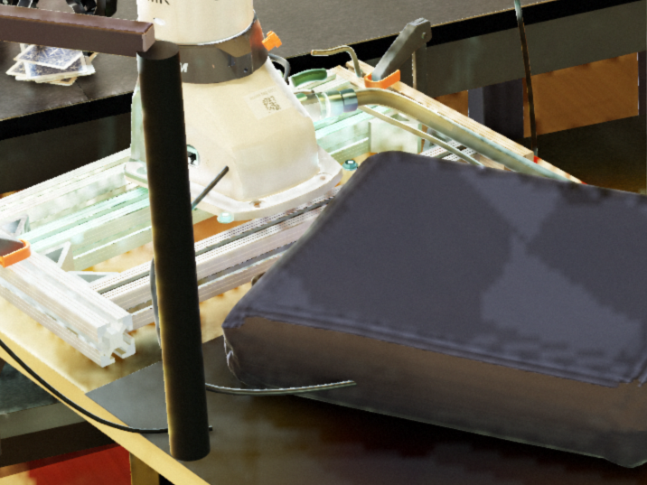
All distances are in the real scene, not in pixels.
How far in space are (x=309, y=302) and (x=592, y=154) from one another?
3.495 ft

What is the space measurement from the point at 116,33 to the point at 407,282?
411 mm

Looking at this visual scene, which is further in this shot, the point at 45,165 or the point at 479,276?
the point at 45,165

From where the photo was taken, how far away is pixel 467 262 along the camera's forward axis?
10.168 ft

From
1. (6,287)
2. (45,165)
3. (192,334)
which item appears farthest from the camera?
(45,165)

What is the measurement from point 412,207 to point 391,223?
3.4 cm

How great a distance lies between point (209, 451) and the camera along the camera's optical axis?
300.4 cm

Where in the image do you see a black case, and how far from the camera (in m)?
[485,323], 3.007 m

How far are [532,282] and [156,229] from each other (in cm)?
37.3

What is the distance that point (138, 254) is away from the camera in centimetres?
332.2

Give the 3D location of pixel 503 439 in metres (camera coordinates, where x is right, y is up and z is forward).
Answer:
(0.157, -0.171, 3.006)

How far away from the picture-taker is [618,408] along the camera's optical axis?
9.548 feet

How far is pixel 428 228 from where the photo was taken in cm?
315.6

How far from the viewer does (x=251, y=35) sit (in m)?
3.284

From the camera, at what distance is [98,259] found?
330.7 centimetres

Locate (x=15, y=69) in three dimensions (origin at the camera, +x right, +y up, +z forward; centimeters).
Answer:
(-32.4, 18.3, 364.1)

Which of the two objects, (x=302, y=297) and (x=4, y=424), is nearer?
(x=302, y=297)

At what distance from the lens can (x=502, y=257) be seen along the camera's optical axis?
3.103m
